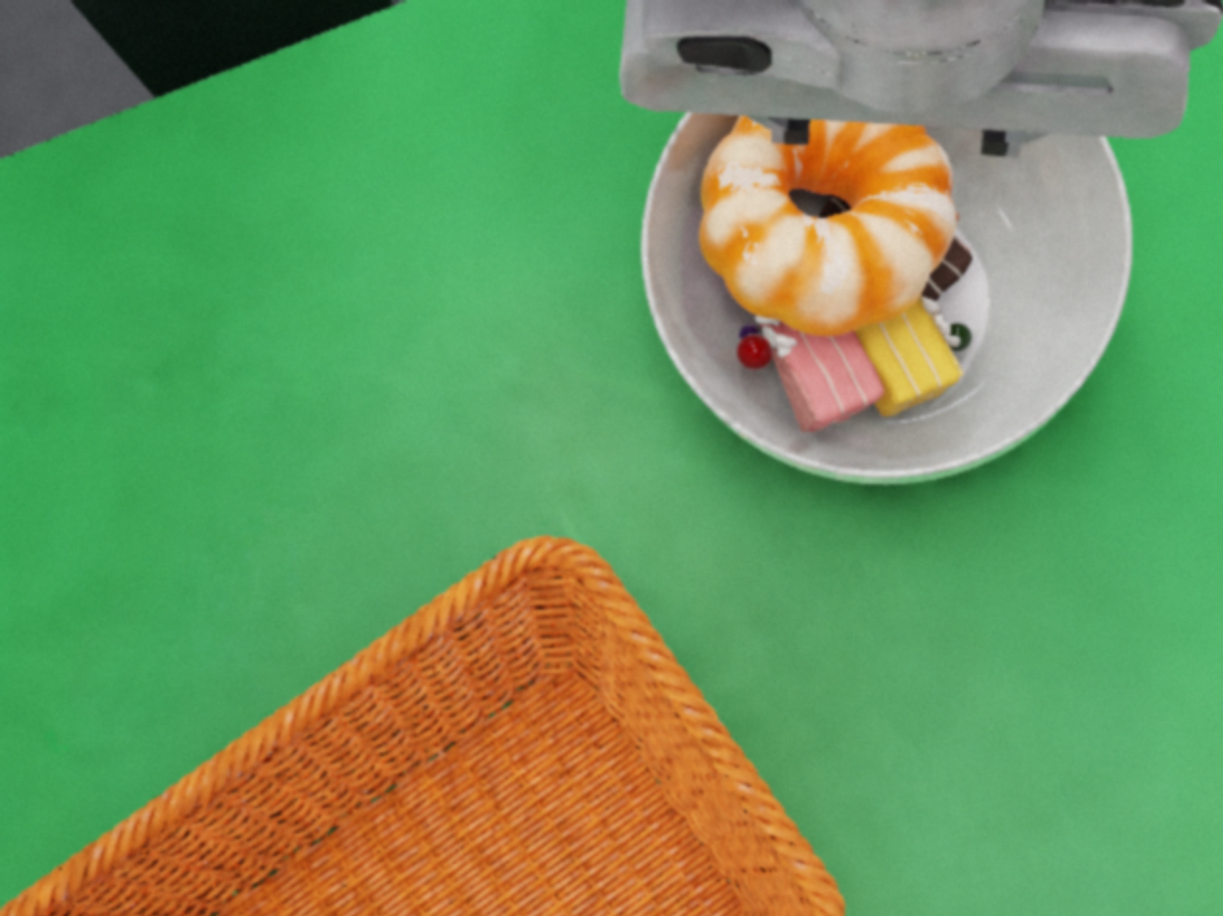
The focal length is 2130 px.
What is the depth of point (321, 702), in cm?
85.1
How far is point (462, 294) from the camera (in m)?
0.981
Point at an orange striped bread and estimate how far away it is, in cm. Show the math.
Position in the image: (913, 213)
Edge pixels: (700, 221), (954, 234)
Apparent size = √((954 - 700)² + (234 - 221)²) = 254 px
Physical size ≈ 10.7 cm
Depth = focal length × physical size / apparent size = 2130 × 10.7 / 254 = 89.7 cm
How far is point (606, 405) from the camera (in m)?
0.963
